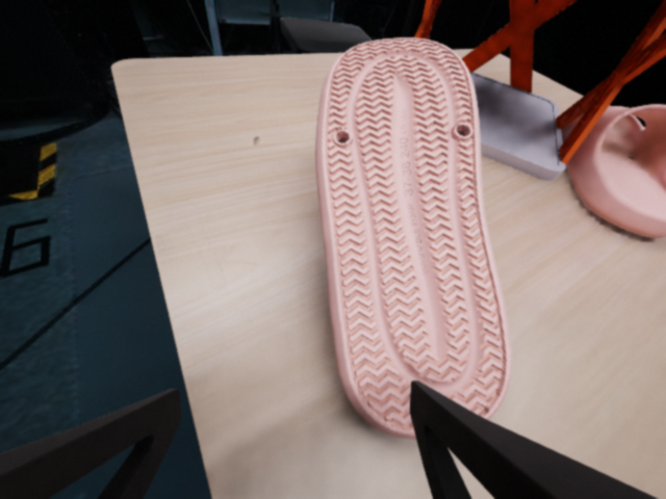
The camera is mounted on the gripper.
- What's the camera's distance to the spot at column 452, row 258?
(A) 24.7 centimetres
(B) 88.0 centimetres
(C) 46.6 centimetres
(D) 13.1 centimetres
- (D) 13.1 centimetres
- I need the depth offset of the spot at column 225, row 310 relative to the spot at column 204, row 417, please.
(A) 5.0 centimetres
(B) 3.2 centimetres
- (B) 3.2 centimetres
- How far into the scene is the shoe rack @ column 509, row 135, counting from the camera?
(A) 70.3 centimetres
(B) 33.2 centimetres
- (B) 33.2 centimetres
